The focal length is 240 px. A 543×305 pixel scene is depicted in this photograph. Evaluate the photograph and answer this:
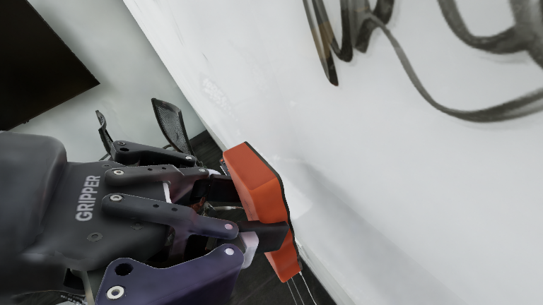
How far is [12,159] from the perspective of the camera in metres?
0.09

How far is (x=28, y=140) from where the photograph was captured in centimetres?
10.3

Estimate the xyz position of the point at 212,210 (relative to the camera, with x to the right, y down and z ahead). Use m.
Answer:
(-0.334, 0.326, 1.376)

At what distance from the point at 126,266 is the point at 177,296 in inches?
0.91

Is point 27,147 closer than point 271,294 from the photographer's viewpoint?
Yes

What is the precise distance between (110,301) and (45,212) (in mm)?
53

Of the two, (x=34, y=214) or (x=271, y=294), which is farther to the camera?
(x=271, y=294)

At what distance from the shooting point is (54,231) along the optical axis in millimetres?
98

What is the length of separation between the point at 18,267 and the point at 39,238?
1.0 cm

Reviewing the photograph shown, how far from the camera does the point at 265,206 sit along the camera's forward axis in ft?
0.49

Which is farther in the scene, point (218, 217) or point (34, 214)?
point (218, 217)

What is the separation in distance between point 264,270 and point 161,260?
4.782 feet

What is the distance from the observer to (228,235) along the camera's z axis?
12.9 cm

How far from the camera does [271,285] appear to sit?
4.465ft

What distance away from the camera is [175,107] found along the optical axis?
123.8 cm

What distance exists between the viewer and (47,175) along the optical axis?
0.10m

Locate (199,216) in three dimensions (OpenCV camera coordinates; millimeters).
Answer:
(-40, 35, 133)
